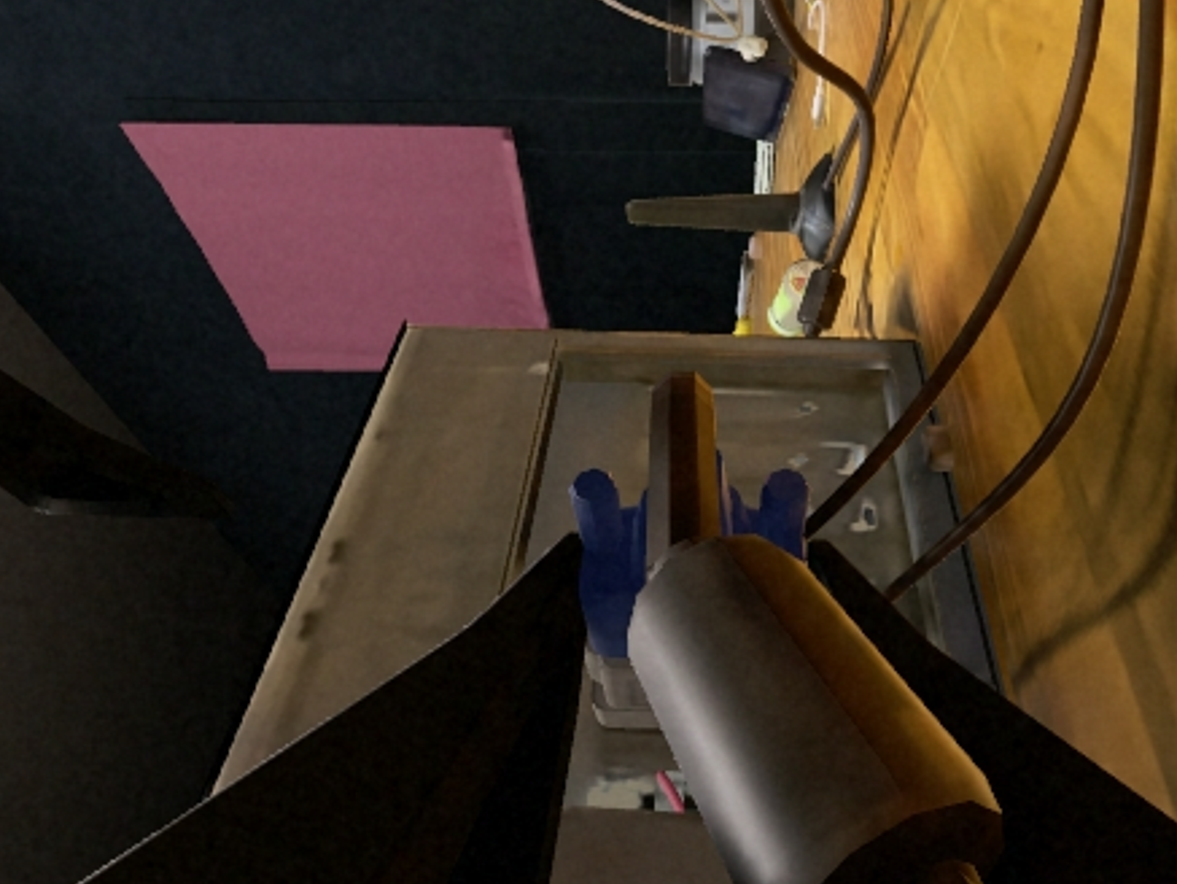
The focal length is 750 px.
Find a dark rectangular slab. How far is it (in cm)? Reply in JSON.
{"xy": [752, 111], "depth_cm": 70.5}
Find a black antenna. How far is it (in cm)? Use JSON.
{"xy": [790, 208], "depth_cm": 45.0}
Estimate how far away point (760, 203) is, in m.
0.45
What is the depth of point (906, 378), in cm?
24.3
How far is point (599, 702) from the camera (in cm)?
13.8
